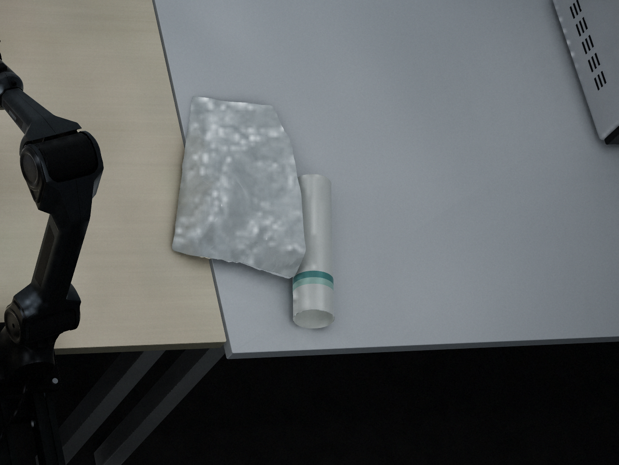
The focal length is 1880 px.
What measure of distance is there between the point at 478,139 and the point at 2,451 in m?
1.142

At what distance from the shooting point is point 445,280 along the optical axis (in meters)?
3.268

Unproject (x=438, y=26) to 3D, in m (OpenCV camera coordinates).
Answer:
(0.243, -0.388, 3.540)

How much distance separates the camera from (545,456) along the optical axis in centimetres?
412.0

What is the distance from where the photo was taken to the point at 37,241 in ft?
9.727

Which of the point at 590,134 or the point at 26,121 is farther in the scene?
the point at 590,134

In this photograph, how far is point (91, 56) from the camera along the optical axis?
3175mm

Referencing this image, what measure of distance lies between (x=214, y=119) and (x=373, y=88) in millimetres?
355

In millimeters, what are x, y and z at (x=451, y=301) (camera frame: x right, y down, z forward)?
(247, 119, 3252)

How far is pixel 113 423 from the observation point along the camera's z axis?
371.4 centimetres

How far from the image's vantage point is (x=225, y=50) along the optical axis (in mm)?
3298

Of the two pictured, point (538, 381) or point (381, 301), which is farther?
point (538, 381)

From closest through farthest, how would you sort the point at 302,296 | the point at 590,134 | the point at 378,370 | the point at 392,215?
the point at 302,296 < the point at 392,215 < the point at 590,134 < the point at 378,370

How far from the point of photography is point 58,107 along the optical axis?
3.099 m

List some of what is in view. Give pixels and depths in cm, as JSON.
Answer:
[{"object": "crumpled bag", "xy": [222, 185], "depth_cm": 305.3}]

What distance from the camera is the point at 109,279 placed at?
9.803 ft

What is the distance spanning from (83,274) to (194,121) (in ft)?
1.222

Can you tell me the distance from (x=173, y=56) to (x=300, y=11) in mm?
293
